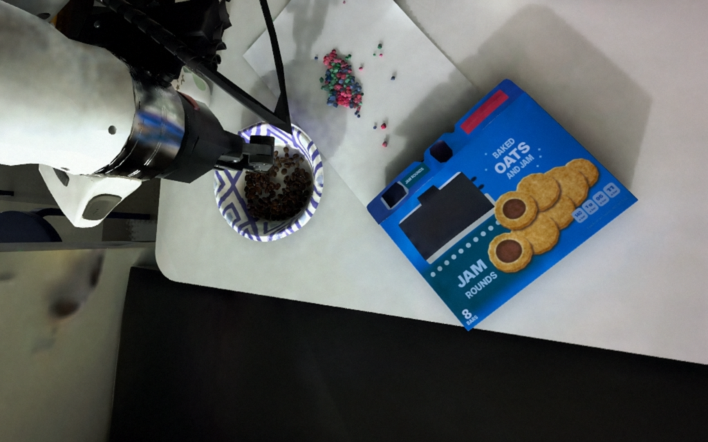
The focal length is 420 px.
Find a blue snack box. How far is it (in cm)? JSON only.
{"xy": [450, 228], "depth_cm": 43.1}
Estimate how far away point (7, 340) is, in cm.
74.4
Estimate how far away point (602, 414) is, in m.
0.642
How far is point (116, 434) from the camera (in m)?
0.953
